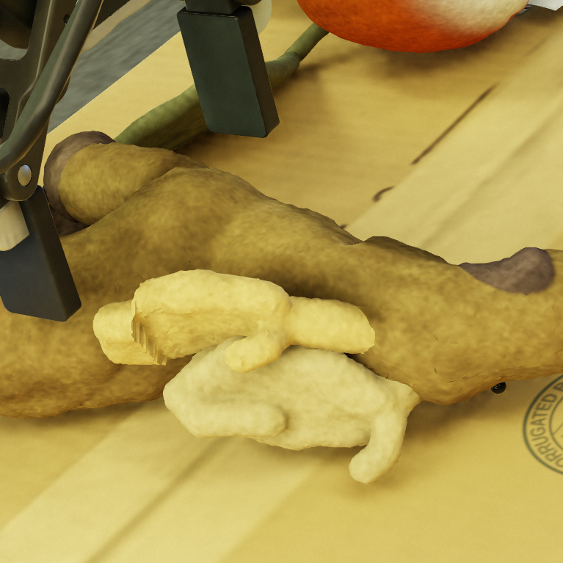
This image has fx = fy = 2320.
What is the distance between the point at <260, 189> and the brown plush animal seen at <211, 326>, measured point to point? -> 6.3 inches
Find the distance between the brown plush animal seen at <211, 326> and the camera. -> 22.4 inches
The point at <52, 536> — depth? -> 23.3 inches
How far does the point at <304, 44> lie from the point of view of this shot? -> 30.8 inches
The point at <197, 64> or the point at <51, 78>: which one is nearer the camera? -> The point at <51, 78>
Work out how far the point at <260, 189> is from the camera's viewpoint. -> 28.5 inches
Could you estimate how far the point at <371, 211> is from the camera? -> 27.3 inches
